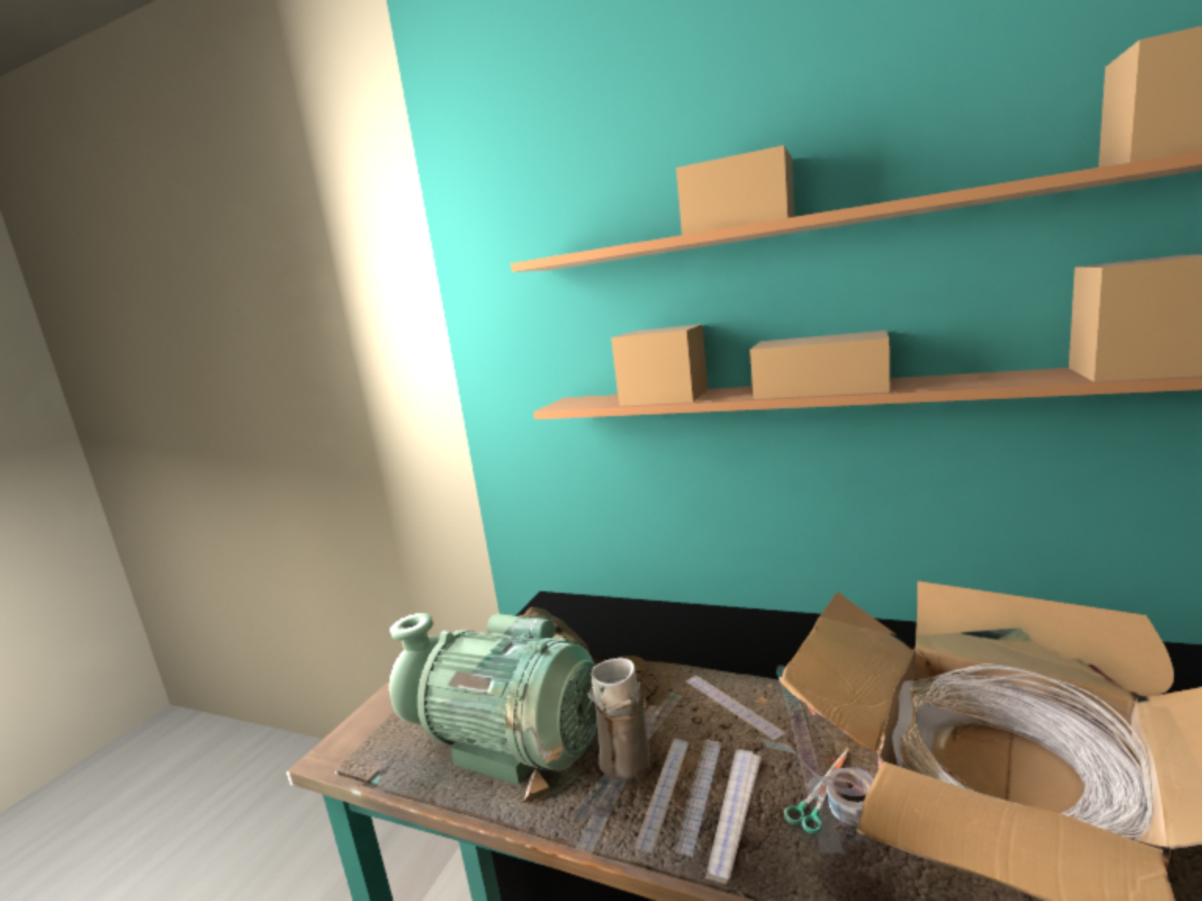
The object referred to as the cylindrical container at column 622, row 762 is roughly 7.3 inches long.
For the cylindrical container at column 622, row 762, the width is 3.0 inches.
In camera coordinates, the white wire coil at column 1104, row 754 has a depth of 34.5 inches.
